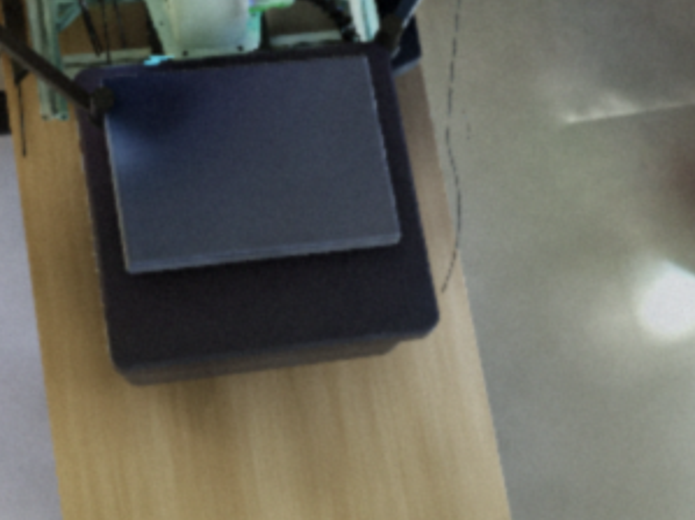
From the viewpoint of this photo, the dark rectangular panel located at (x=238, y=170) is 8ft away.
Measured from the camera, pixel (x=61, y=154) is 8ft away.
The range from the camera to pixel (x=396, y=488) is 8ft.
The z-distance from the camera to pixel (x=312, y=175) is 8ft.
